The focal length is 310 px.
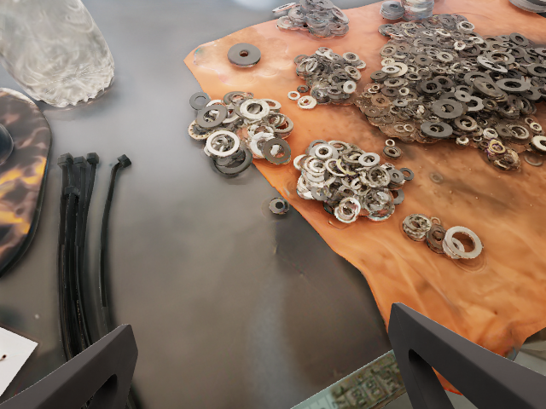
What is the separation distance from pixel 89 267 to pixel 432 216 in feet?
0.807

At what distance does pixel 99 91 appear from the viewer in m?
0.280

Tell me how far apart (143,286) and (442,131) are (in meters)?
0.260

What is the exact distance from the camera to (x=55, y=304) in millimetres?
193

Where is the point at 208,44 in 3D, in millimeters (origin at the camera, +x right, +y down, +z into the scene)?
(-70, -175, 334)

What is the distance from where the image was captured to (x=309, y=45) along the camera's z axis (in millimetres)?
337

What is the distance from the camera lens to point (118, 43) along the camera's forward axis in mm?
335

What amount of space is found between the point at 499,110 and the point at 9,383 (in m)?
0.408

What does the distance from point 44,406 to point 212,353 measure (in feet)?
0.414

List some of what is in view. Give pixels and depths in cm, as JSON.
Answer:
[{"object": "black cable ties", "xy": [75, 283], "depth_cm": 20.0}]

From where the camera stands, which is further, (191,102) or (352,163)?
(191,102)

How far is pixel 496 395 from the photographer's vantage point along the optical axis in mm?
60

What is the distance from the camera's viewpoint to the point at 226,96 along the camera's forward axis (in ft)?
0.915

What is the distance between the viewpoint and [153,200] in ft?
0.766

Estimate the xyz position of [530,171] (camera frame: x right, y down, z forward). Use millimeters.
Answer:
(211, -27, 251)

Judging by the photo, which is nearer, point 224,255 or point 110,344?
point 110,344

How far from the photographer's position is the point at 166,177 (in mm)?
245

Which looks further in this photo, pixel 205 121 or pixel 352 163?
pixel 205 121
